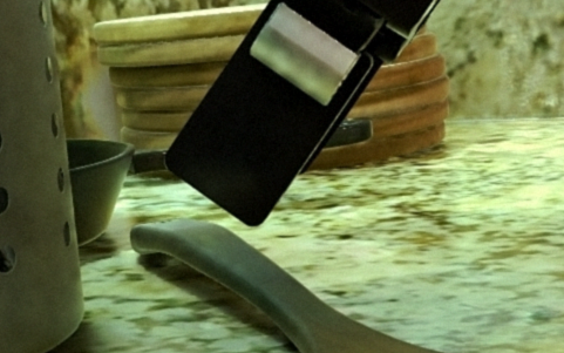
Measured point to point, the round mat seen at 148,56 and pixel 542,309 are 0.35 m apart.
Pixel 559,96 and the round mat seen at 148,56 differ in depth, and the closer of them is the round mat seen at 148,56.
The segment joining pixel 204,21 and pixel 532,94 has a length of 0.22 m.
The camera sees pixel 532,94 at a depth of 0.79 m.
